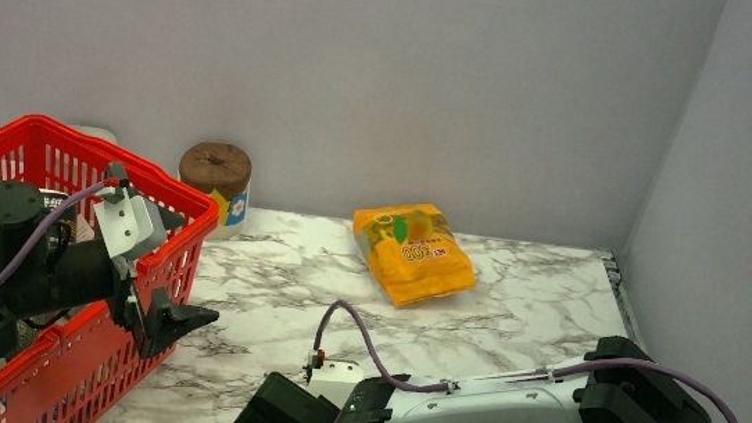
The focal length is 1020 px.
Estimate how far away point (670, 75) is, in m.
1.52
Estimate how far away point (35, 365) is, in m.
1.01
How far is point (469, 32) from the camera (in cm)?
148.8
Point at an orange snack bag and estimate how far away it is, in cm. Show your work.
Pixel: (414, 244)
Opposite edges: (365, 260), (455, 241)
Size in pixels = sqrt((455 - 365)**2 + (260 - 241)**2) = 92 px
True size ~ 13.9 cm
Depth = focal length * true size / size in pixels = 1020 * 13.9 / 92 = 154.1 cm
